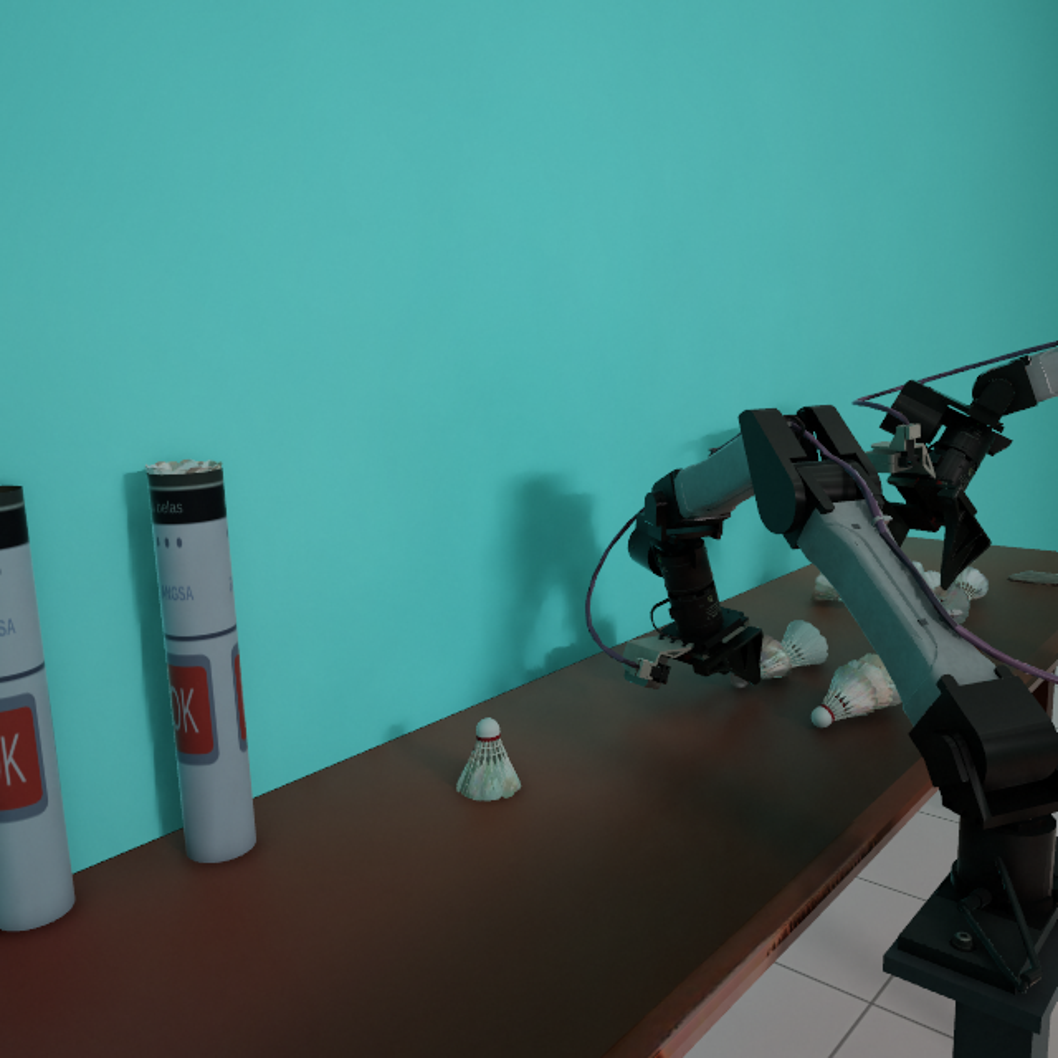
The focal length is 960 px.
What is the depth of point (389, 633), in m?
1.059
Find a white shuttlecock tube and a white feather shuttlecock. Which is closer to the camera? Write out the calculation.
White shuttlecock tube: pixel (197, 714), depth ≈ 80.0 cm
White feather shuttlecock: pixel (809, 638), depth ≈ 124.4 cm
Compare the depths: 80.0 < 124.4
Closer: white shuttlecock tube
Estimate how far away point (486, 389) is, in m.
1.138
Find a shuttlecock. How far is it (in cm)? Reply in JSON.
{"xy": [486, 776], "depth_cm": 92.9}
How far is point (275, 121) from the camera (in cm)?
89.2
